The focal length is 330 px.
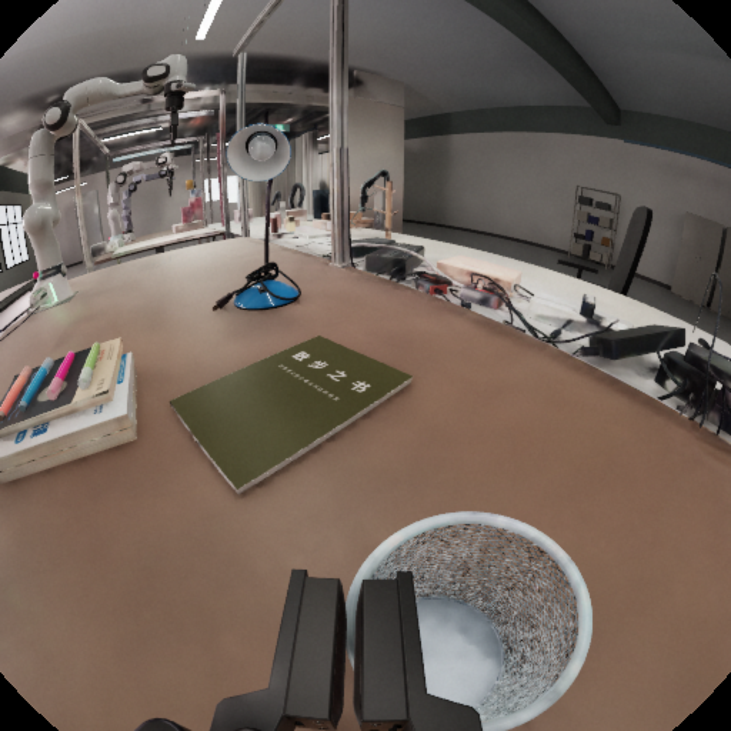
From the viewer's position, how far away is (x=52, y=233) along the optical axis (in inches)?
29.08

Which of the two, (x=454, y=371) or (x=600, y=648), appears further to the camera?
(x=454, y=371)

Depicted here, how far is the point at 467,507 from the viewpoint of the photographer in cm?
23.6

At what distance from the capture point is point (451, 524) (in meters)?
0.121

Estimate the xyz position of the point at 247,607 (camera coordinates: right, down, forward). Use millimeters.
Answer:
(-75, 155, 161)

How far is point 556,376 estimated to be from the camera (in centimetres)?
41.1

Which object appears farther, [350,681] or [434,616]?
[434,616]

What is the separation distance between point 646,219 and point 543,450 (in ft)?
4.714

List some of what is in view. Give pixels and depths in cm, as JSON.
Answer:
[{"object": "white book", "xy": [63, 429], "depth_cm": 24.2}, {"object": "green book", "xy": [257, 436], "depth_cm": 29.6}, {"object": "mesh pen holder", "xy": [477, 670], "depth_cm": 12.0}, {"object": "blue desk lamp", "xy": [261, 152], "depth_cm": 46.9}]

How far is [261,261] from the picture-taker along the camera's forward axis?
1071 millimetres

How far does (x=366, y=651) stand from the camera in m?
0.061

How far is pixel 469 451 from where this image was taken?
292 millimetres

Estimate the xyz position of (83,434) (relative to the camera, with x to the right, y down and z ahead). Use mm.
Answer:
(-296, 73, 251)

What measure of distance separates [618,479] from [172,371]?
0.564m

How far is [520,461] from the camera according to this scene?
27.7 centimetres

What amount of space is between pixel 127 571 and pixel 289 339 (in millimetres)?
399

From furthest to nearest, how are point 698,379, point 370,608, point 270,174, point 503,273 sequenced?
point 503,273, point 270,174, point 698,379, point 370,608

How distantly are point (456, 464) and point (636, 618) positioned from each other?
0.685 ft
